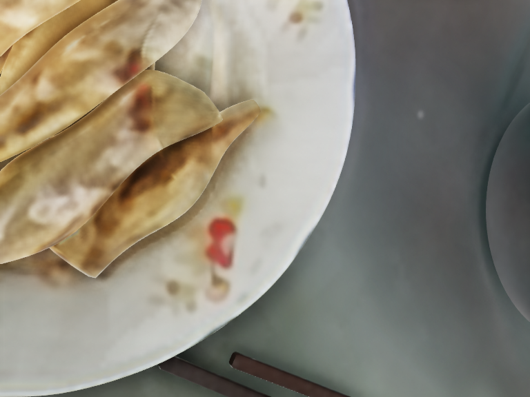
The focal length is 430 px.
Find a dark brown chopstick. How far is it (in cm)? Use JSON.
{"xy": [251, 366], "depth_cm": 17.6}
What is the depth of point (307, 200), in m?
0.150
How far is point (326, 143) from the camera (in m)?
0.154
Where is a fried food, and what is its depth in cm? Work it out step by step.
Position in the image: (116, 38)
Opposite edges: (66, 34), (111, 94)
Size in the image = √((111 − 66)² + (94 − 34)²) = 75 px
True size ≈ 2.2 cm
Distance from the camera = focal length × true size ÷ size in the image = 430 × 2.2 ÷ 75 = 12.6 cm
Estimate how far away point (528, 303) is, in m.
0.201
